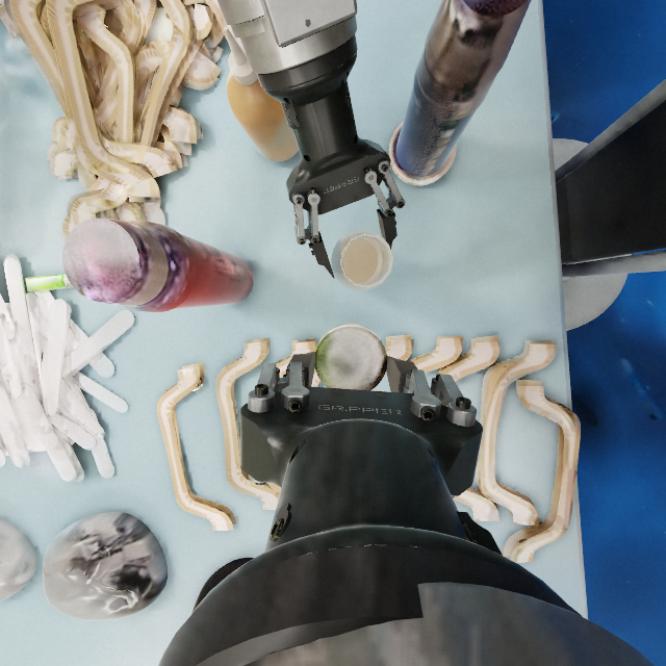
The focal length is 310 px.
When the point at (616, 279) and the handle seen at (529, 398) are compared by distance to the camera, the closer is the handle seen at (529, 398).
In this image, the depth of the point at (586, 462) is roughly one hundred eighteen centimetres.
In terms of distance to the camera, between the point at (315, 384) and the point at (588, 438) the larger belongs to the point at (588, 438).
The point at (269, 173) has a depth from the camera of forty-four centimetres.
